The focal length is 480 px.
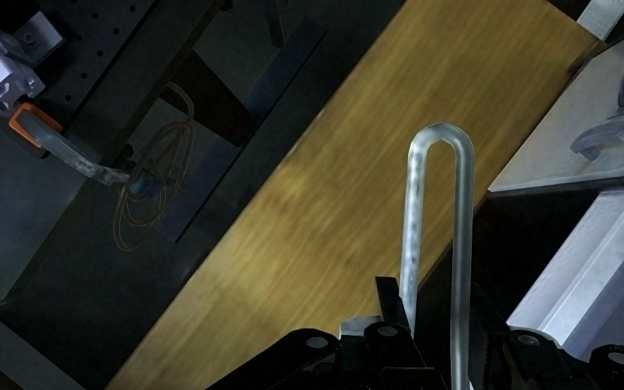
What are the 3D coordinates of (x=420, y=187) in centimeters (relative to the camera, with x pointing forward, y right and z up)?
(14.3, 3.3, 0.2)

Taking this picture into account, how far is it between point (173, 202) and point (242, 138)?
0.748ft

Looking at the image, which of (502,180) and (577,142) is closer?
(577,142)

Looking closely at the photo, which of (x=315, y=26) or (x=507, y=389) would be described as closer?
(x=507, y=389)

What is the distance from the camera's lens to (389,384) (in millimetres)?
91

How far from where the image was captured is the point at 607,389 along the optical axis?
4.28 inches

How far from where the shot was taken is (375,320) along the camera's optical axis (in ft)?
0.45

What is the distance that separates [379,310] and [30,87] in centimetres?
41.2

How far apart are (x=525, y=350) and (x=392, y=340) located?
0.103 ft

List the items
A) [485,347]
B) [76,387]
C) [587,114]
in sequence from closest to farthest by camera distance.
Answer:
[485,347] → [587,114] → [76,387]

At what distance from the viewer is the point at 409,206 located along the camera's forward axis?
14.4 centimetres

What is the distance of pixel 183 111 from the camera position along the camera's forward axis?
2.415 feet

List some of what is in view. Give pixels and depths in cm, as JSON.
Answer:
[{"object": "bent metal handle", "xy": [459, 309], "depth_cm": 14.3}]

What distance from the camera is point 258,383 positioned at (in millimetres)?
95

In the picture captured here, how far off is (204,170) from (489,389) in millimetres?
1070

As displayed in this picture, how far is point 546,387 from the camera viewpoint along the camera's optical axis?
0.09m

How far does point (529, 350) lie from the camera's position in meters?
0.11

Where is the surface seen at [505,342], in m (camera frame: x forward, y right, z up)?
(0.118, 0.048, -0.036)
